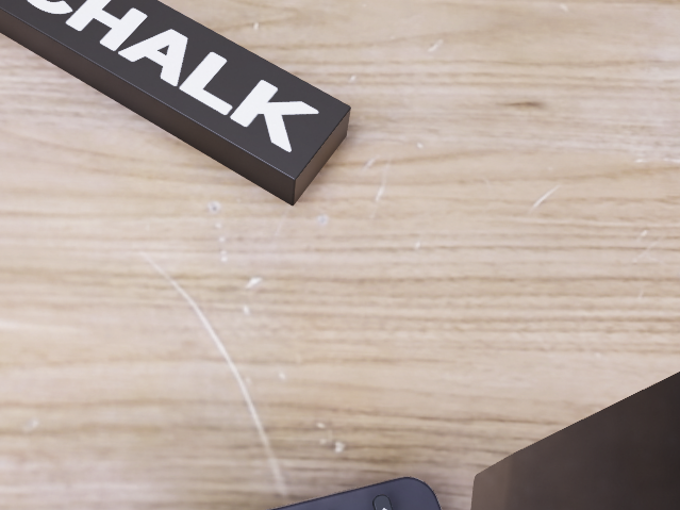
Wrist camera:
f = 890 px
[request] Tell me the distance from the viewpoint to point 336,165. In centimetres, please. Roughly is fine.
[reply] 38 cm
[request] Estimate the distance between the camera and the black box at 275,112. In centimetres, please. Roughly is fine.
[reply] 36 cm
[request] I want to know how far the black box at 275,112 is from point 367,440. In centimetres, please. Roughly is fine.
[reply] 14 cm
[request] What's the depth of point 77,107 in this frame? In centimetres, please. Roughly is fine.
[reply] 38 cm
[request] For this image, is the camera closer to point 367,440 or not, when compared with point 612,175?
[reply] yes
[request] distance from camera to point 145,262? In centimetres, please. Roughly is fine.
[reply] 35 cm
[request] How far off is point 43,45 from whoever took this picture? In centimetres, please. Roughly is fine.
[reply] 38 cm
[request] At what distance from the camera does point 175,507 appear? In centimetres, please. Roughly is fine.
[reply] 31 cm
